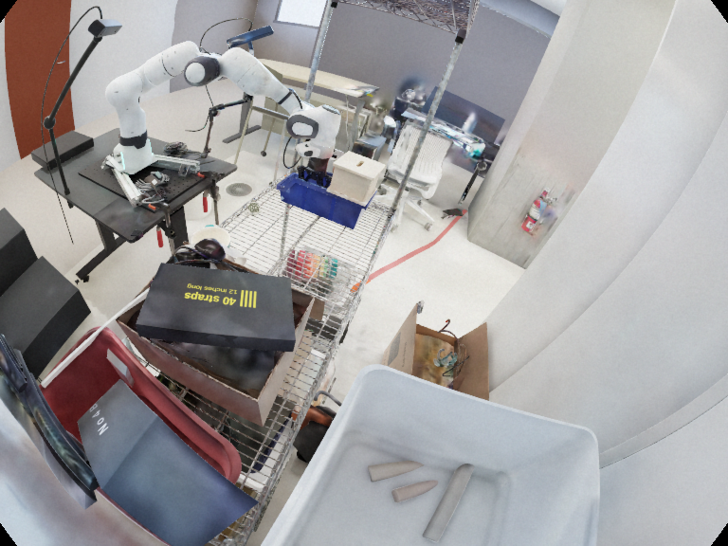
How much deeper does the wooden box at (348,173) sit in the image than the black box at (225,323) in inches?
Approx. 21.3 inches
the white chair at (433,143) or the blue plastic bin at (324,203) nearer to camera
The blue plastic bin
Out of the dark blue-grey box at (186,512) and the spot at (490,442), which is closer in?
The dark blue-grey box at (186,512)
